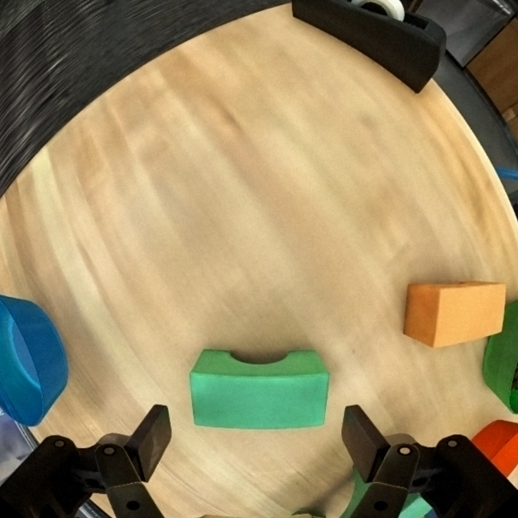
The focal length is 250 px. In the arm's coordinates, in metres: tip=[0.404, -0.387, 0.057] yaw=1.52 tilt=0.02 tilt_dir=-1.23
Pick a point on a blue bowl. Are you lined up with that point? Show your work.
Blue bowl: pixel (10, 374)
Going straight down, the gripper lands at: (256, 409)
Error right in the image ≈ -0.246 m
Error up in the image ≈ -0.042 m (as if seen from straight overhead; perspective puts the point's pixel above the landing spot)
Image right, in the arm's axes = (cos(yaw), sin(yaw)) = (cos(1.52), sin(1.52)) = (0.051, 0.999)
Image up, in the arm's axes = (-sin(yaw), cos(yaw)) = (-0.999, 0.051)
Move = error right · image right + error up · image up = -0.246 · (0.051, 0.999) + (-0.042) · (-0.999, 0.051) = (0.029, -0.248) m
Target = tip + move = (0.404, -0.387) + (0.029, -0.248) = (0.433, -0.635) m
Distance to move = √(0.029² + (-0.248)²) = 0.250 m
Lined up (within 0.02 m)? 0.250 ≥ 0.02, so no
